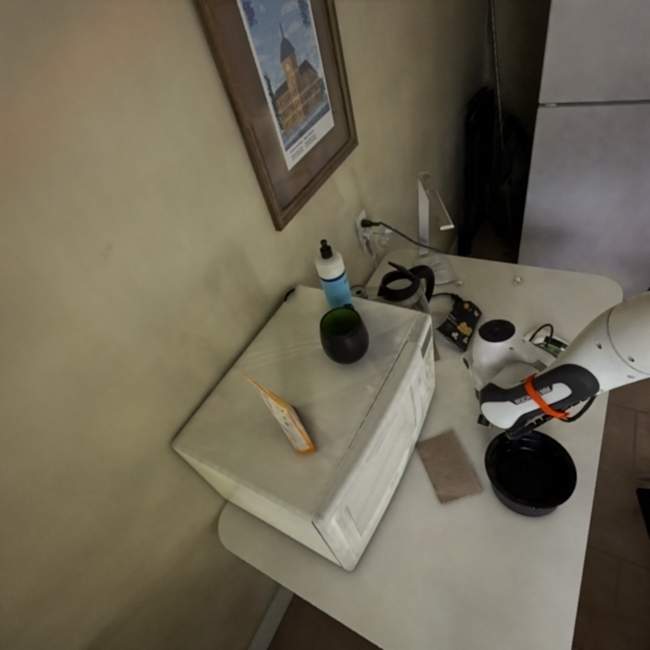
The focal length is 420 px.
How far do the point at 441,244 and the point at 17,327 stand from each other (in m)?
2.15

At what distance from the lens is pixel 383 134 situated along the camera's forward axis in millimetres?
1468

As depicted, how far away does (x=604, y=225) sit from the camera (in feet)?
5.95

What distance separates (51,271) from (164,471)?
48.8 centimetres

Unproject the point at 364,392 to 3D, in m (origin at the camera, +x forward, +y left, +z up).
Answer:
(0.875, -0.083, -0.141)

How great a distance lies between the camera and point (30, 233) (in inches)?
23.15

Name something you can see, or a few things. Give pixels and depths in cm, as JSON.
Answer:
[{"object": "black mug", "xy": [339, 331], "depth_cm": 96.4}, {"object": "brown paper sheet", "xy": [449, 468], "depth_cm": 103.7}, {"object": "blue label soap bottle", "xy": [339, 286], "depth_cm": 96.0}, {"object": "black bowl", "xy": [553, 481], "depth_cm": 91.6}, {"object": "thin upright stand", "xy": [427, 194], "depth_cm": 117.8}]

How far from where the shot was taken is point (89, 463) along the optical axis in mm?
743

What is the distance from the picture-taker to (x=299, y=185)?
1.10m

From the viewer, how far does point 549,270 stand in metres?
1.41

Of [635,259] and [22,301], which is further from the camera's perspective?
[635,259]

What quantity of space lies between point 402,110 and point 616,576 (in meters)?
1.79

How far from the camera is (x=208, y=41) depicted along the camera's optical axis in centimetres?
76.7

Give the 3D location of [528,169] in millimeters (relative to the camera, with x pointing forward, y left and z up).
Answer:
(2328, -1130, 862)

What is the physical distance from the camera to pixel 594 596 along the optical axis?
1392 millimetres

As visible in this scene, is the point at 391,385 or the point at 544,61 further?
the point at 544,61

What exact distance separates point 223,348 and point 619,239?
70.56 inches

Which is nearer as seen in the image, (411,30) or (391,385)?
(391,385)
